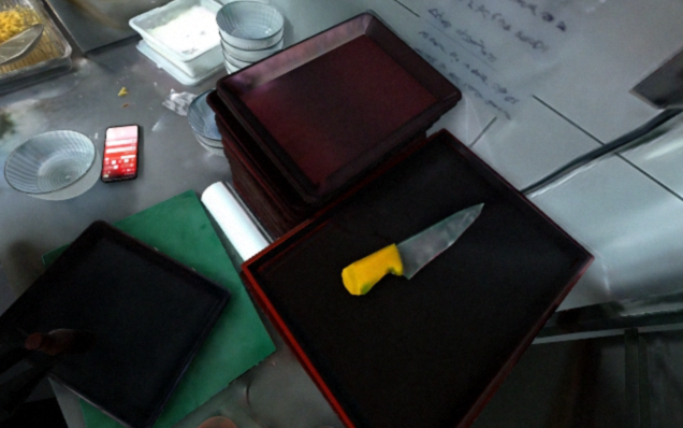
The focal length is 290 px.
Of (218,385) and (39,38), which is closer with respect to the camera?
(218,385)

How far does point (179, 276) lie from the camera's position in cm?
54.2

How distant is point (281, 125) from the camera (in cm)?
41.4

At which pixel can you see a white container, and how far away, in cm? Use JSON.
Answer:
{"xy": [191, 52], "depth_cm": 75.3}

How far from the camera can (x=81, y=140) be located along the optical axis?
57.4cm

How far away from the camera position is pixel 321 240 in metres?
0.421

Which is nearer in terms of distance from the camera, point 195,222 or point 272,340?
point 272,340

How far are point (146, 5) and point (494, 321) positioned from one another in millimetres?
1117

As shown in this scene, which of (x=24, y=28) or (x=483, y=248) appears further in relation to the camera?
(x=24, y=28)

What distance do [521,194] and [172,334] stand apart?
0.637 meters

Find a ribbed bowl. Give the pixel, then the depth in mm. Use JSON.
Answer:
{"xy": [55, 177], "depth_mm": 555}

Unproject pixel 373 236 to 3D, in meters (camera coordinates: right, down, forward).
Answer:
(0.044, 0.030, 0.439)

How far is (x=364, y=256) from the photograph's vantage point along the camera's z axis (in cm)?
42.3

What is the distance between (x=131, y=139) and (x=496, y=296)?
0.812 metres

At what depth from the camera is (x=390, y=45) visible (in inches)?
19.85

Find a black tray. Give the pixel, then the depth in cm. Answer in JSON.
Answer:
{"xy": [135, 283], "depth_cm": 52.3}

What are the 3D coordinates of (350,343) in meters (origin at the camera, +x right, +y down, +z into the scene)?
(0.009, 0.157, 0.373)

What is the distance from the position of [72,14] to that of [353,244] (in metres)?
0.928

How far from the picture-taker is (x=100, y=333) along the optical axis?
48.1cm

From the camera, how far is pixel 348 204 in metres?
0.453
